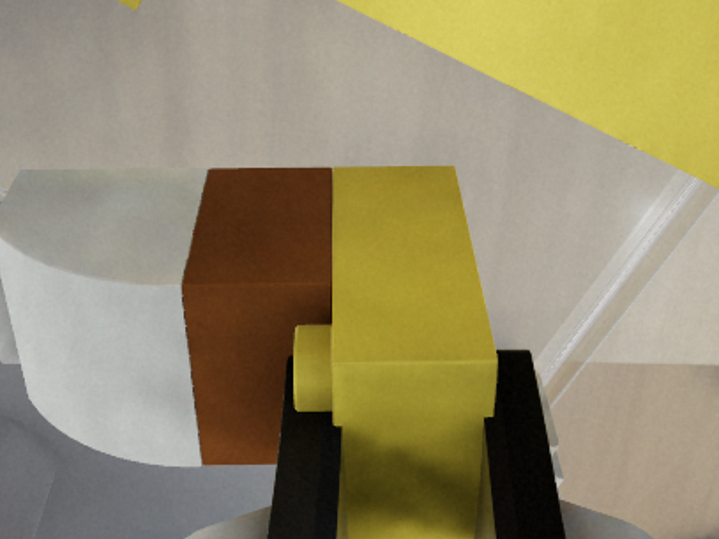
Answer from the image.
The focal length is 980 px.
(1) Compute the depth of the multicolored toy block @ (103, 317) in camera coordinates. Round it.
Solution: roughly 0.13 m
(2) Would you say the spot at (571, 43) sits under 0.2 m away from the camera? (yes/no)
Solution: yes
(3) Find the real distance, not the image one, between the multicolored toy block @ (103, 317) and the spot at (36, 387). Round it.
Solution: roughly 0.03 m
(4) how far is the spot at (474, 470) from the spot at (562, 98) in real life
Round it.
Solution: roughly 0.06 m
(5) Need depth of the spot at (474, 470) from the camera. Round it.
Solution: roughly 0.12 m
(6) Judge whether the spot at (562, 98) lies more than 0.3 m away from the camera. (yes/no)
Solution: no
